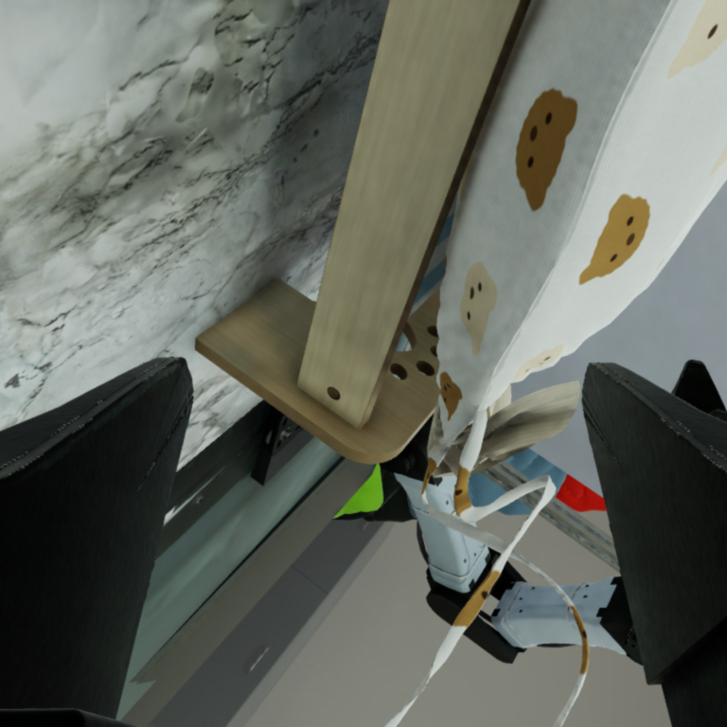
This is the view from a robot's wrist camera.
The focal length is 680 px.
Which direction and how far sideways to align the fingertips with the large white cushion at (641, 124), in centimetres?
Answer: Right by 7.9 cm.
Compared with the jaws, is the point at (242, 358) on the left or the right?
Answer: Left.
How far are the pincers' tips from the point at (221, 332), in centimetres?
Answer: Approximately 33.1 cm.
